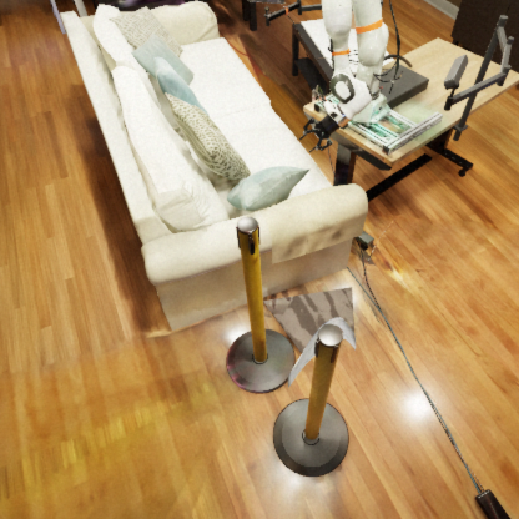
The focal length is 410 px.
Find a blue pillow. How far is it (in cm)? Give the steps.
Pixel: (257, 195)
Edge pixels: (229, 202), (308, 172)
Apparent span = √((308 − 229)² + (202 − 172)²) = 85 px
Actual span ≈ 38.9 cm
Distance = focal length × actual span ÷ apparent span = 410 × 38.9 ÷ 85 = 187.6 cm
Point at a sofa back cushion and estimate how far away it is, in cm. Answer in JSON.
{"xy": [154, 149], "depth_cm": 176.8}
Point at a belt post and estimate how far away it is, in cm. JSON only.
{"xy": [322, 429], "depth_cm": 188.8}
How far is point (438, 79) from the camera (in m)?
2.328
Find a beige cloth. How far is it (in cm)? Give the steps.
Pixel: (316, 221)
Edge pixels: (307, 193), (325, 248)
Apparent span = √((325 − 307)² + (248 − 193)²) = 58 px
Actual span ≈ 28.2 cm
Distance = focal length × actual span ÷ apparent span = 410 × 28.2 ÷ 58 = 199.3 cm
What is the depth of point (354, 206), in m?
1.894
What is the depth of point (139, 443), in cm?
188.3
